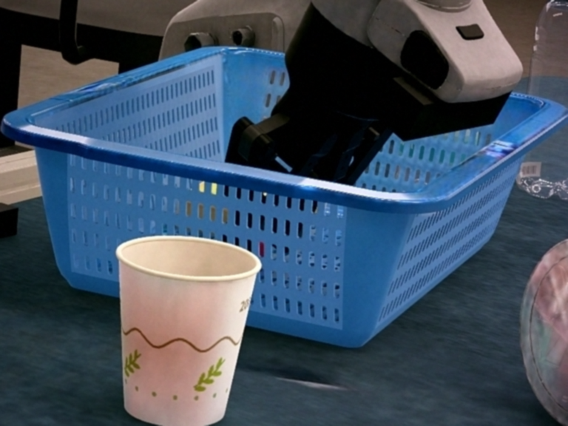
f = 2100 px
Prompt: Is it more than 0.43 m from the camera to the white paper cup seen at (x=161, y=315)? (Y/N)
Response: Y.

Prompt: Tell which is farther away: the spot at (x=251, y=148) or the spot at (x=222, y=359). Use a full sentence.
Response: Ranking the spot at (x=251, y=148) and the spot at (x=222, y=359) by depth, the farther comes out as the spot at (x=251, y=148).

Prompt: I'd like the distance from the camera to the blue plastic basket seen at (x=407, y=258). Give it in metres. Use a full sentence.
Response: From the lens, the blue plastic basket seen at (x=407, y=258) is about 1.172 m away.

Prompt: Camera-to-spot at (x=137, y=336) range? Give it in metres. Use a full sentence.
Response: In camera coordinates, the spot at (x=137, y=336) has a depth of 1.019 m.

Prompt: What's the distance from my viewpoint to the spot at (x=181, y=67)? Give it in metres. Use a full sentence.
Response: Measured from the camera, the spot at (x=181, y=67) is 1.391 m away.

